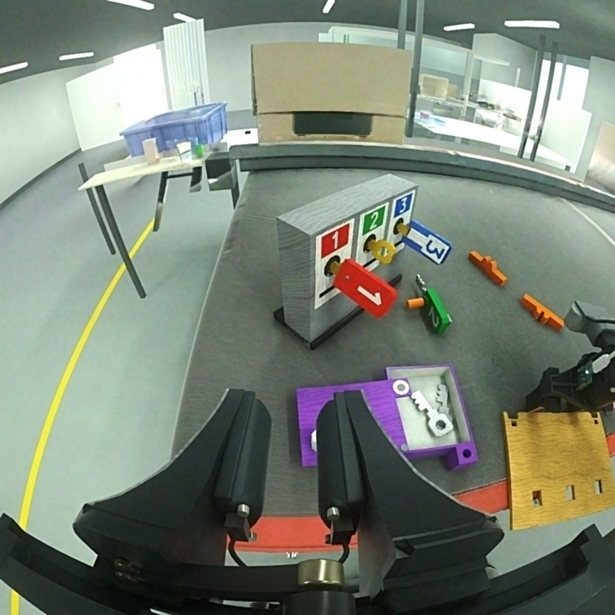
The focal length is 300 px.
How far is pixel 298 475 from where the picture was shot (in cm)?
28.8

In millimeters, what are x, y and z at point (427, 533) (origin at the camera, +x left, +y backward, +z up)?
(-22, -42, -42)

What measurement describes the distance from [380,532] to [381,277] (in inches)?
16.85

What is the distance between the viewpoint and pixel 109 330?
4.767 feet

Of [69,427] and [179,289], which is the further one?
[179,289]

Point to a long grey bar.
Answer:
(435,154)

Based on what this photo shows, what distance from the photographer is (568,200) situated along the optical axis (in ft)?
3.063

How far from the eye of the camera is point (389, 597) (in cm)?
4.1

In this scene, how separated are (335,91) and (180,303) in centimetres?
131.8

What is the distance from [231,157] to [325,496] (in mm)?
986

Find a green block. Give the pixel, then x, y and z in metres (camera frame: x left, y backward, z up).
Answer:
(442, 321), at (-0.192, -0.400, -0.019)

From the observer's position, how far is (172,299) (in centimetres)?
162.3

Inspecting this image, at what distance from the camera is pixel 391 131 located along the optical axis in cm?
95.5

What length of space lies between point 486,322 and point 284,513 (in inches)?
16.19

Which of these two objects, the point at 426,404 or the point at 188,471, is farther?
the point at 426,404

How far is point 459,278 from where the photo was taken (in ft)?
1.698

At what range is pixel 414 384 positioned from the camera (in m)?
0.359

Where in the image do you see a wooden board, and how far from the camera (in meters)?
(536, 459), 0.267 meters

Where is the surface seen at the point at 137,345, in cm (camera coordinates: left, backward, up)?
(88.2, -138.5, -19.4)

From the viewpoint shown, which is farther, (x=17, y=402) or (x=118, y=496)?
(x=17, y=402)
